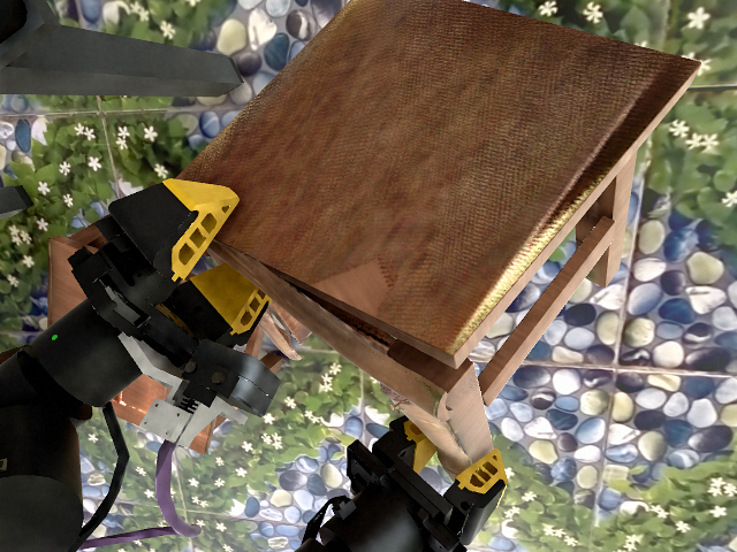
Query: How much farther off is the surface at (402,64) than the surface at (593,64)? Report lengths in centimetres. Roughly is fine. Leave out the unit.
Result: 5
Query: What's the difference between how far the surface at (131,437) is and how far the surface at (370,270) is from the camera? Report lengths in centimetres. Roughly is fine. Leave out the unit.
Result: 76
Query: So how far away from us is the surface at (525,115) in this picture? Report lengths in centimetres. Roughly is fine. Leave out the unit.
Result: 28
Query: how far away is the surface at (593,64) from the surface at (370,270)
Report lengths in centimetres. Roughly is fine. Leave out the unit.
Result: 18
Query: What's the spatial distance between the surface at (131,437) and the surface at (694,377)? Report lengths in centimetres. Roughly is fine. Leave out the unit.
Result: 104
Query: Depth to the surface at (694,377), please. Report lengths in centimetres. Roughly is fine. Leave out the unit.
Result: 74
